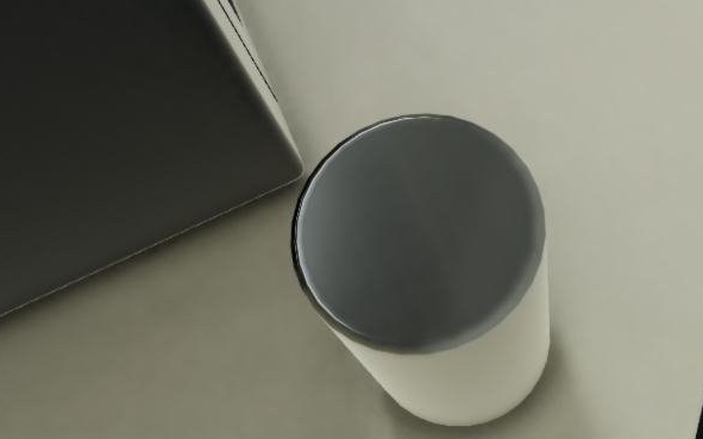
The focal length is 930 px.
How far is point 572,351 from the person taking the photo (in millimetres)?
251

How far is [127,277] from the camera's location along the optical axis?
0.943 ft

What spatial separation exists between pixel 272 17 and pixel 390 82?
0.049 m

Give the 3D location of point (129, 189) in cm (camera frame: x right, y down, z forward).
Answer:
(-6.0, -0.8, 25.3)

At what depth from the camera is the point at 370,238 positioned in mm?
180

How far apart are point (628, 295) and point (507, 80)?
76 mm

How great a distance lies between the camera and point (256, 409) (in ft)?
0.865

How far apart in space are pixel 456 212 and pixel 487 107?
11.2cm

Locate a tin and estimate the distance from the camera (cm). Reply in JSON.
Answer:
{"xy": [382, 243], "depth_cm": 17.9}

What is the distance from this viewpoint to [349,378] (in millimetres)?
261

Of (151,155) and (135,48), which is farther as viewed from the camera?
(151,155)

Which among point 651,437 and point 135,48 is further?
point 651,437

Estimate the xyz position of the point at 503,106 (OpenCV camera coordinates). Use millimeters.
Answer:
(46, -34, 282)

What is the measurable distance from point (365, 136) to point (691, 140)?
0.401ft

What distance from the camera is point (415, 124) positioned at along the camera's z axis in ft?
0.613

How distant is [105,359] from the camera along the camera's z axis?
0.915ft

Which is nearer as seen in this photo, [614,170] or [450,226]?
[450,226]

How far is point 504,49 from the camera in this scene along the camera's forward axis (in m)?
0.289
